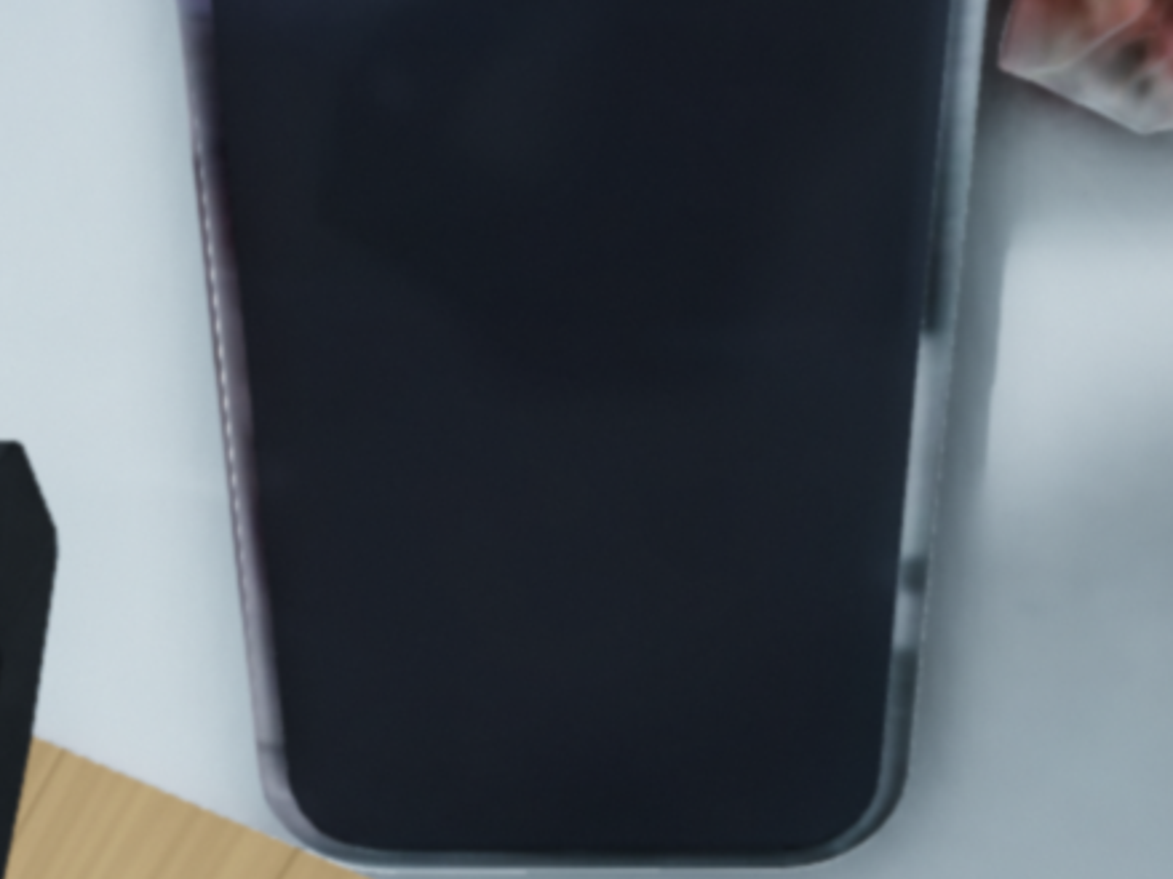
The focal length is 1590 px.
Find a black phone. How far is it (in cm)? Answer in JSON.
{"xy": [661, 442], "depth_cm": 17.0}
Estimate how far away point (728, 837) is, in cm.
19.2
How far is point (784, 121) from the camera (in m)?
0.156
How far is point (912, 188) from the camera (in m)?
0.159
